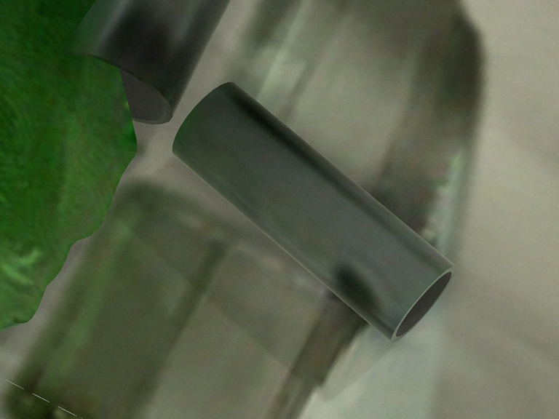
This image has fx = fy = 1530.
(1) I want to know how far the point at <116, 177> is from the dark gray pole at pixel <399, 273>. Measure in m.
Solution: Just about 0.085 metres.
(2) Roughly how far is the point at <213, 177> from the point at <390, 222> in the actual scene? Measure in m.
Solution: About 0.050 metres.
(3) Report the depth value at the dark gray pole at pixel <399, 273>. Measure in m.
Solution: About 0.392 metres.
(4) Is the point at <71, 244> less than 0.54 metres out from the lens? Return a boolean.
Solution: true
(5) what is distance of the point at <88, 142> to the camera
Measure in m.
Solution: The depth is 0.418 metres.
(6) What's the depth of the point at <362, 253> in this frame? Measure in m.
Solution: About 0.395 metres from the camera.
